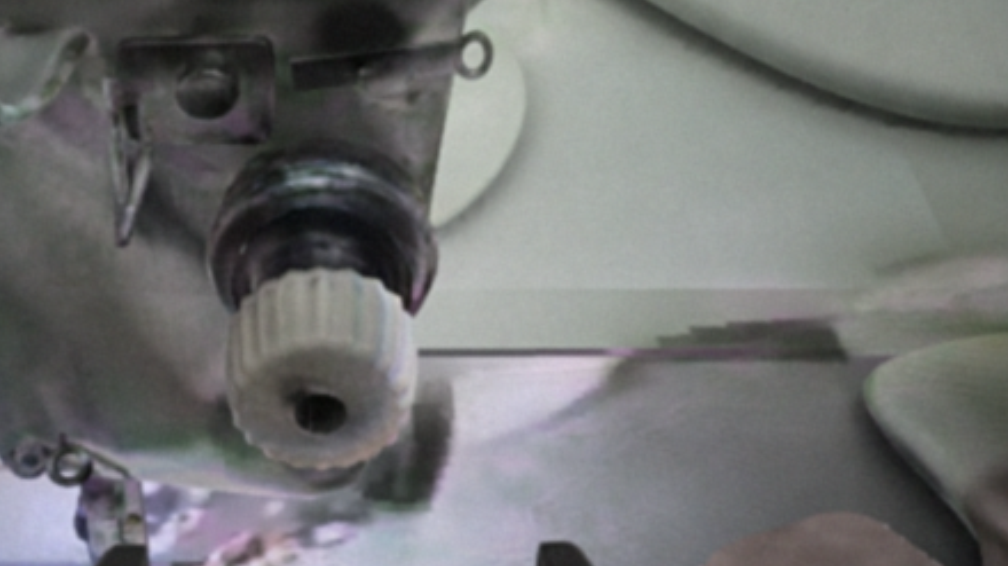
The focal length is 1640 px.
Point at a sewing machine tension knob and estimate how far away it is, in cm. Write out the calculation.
Pixel: (303, 376)
Opposite edges: (320, 266), (320, 469)
Span in the image = 469 − 266 = 203 px
Real span ≈ 2.0 cm
Depth = focal length × real span / span in the image = 1640 × 2.0 / 203 = 16.2 cm
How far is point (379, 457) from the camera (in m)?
0.325
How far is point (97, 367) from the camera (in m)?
0.210
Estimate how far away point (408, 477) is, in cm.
32.1
